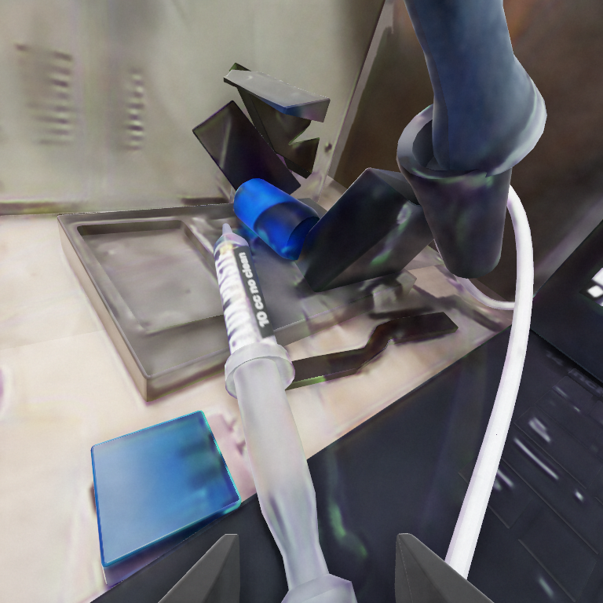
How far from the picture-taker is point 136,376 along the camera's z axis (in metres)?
0.112

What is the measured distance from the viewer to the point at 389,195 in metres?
0.126

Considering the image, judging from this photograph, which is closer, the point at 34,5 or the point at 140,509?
the point at 140,509

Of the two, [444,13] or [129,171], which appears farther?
[129,171]

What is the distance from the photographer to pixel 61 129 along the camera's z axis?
15.7 centimetres

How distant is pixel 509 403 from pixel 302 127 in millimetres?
177

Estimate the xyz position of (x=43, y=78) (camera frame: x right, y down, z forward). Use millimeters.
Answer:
(-108, -93, 143)

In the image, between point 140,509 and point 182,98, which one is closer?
point 140,509

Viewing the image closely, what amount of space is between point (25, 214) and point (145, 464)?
157 millimetres

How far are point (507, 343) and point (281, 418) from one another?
137 mm

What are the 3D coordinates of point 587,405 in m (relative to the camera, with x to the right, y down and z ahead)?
(0.125, 0.045, 0.149)

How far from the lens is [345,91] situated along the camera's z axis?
9.41 inches

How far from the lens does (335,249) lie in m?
0.152

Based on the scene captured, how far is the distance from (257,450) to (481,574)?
65mm

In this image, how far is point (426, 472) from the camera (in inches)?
4.10

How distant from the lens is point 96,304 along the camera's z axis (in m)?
0.132

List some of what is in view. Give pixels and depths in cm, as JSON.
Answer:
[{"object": "white usb cable", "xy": [476, 511], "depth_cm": 7.6}, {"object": "blue soldering iron handle", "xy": [512, 111], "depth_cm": 7.9}, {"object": "flux paste syringe", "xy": [269, 406], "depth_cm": 8.8}, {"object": "black bent strip", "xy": [356, 363], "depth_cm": 14.8}, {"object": "blue cylinder", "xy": [251, 199], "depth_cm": 17.4}]

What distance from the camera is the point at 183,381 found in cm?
11.7
